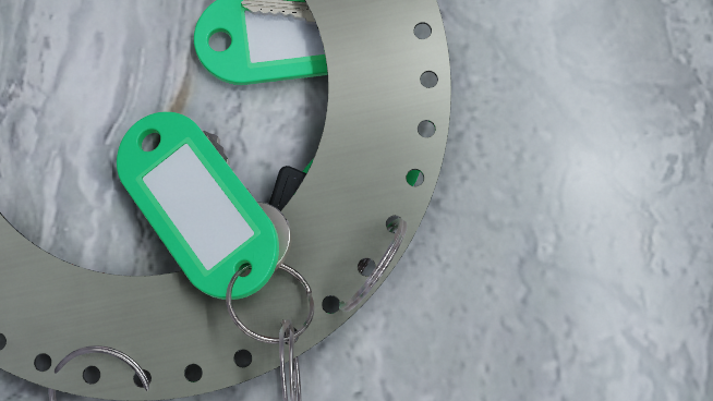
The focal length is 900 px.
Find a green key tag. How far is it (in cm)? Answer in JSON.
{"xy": [186, 187], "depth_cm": 20.1}
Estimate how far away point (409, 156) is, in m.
0.20
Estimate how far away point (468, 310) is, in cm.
20.9
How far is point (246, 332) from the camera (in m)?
0.18
